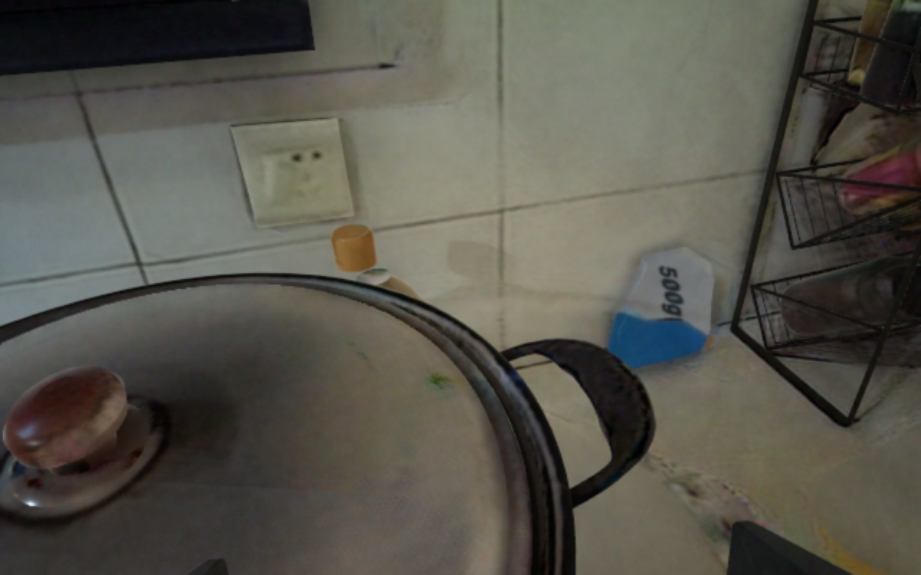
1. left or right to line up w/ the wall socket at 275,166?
Left.
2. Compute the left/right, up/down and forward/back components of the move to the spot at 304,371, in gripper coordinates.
7.0 centimetres to the left, then 4.1 centimetres down, then 15.8 centimetres forward.
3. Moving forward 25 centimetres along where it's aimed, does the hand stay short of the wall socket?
Yes.
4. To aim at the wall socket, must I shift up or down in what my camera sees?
Up.
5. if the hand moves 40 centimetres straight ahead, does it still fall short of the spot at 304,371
No.
